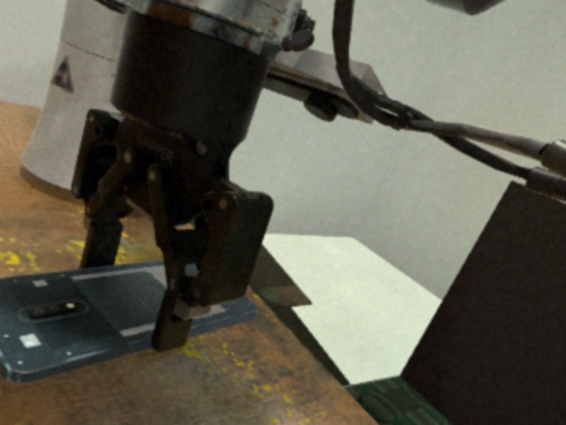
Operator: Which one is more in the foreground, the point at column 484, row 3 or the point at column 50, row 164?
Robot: the point at column 484, row 3
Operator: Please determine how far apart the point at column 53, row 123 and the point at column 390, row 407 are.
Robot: 686 mm
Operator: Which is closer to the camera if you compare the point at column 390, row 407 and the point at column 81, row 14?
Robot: the point at column 81, row 14
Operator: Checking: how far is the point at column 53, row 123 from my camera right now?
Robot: 471 mm
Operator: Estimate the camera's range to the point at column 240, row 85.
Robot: 218 mm
